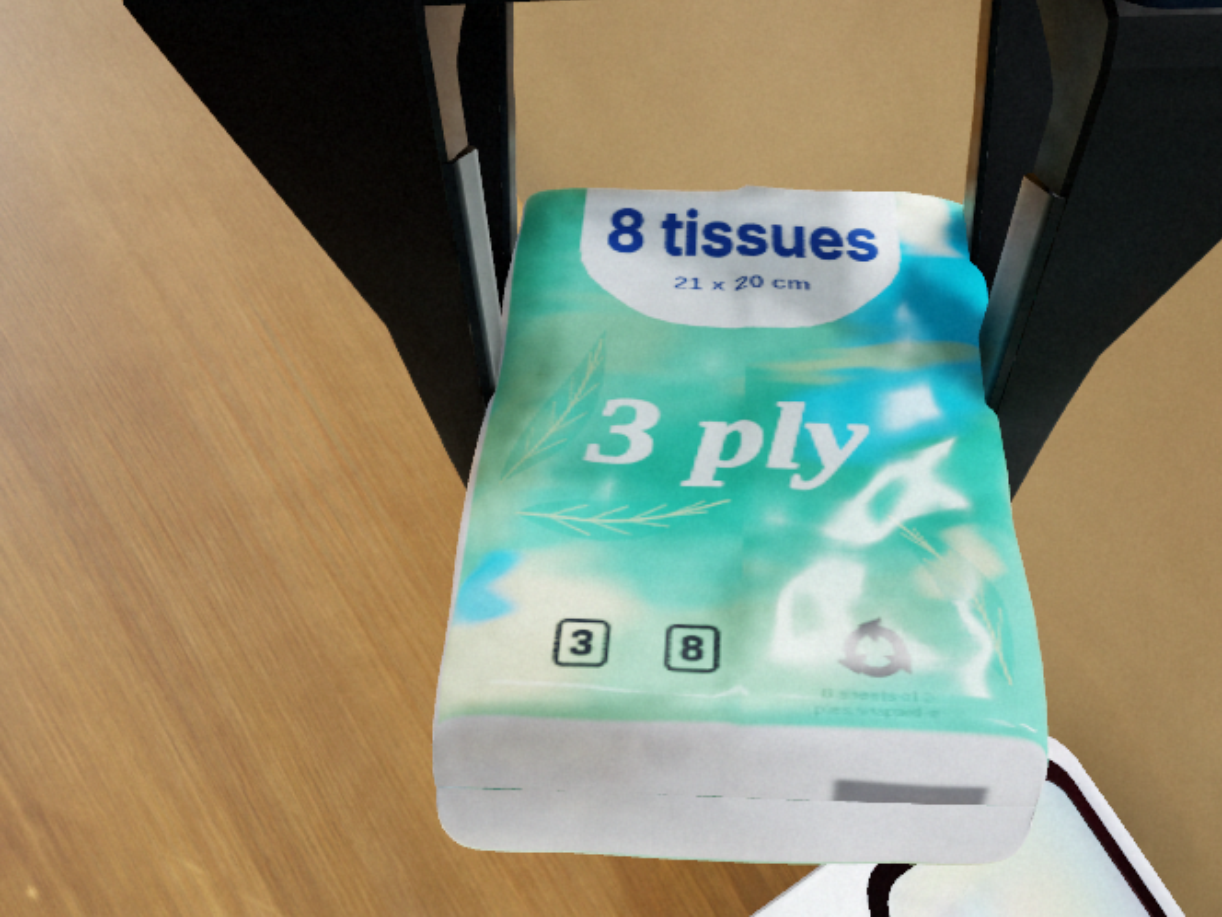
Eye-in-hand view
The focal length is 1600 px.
Operator: Quick check: the teal tissue pack seen at [805, 652] wider than 4.2 inches?
Robot: No
Operator: What's the distance from my viewpoint to the teal tissue pack seen at [805, 652]? (Unit: inches)
Robot: Approx. 5.1 inches
